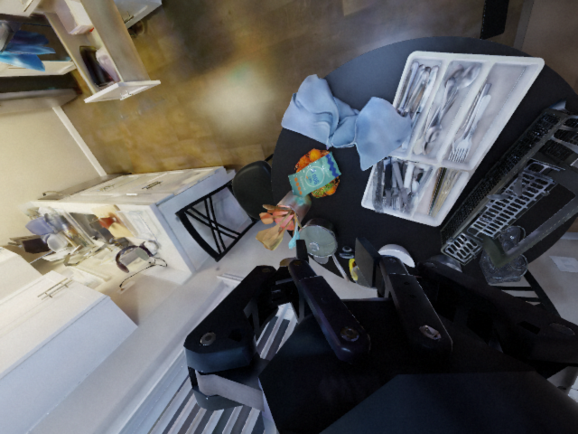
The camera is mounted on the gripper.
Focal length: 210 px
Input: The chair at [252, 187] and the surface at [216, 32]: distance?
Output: ~43.7 in
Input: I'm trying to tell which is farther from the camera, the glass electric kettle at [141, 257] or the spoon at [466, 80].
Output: the glass electric kettle
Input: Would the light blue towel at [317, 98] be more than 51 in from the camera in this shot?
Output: no
